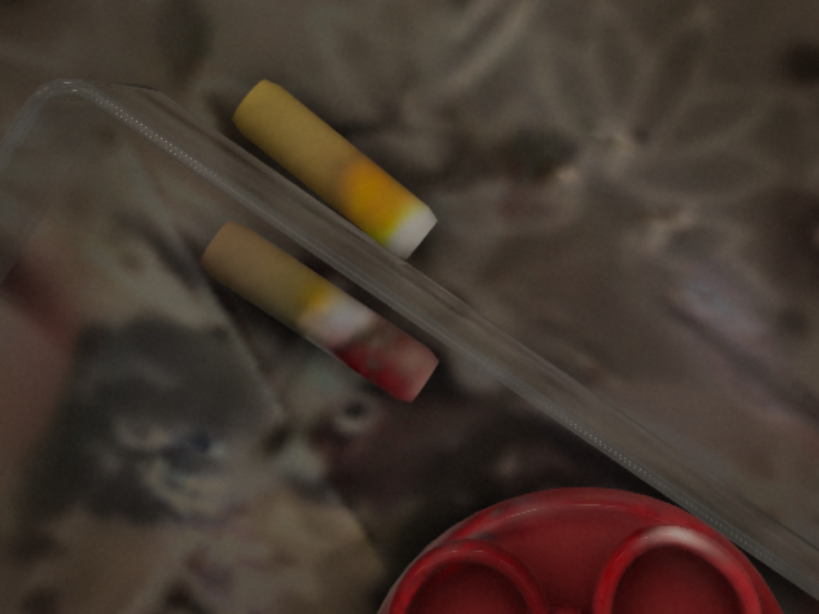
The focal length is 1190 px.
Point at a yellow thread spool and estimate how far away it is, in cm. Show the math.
Location: (282, 130)
Endpoints: (245, 97), (422, 239)
Size in the image = √((422 − 245)² + (239 − 97)²) = 227 px
Real size ≈ 2.1 cm
Depth = focal length × real size ÷ size in the image = 1190 × 2.1 ÷ 227 = 11.0 cm
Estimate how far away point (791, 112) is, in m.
0.121
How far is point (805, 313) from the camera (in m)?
0.125
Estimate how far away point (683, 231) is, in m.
0.123
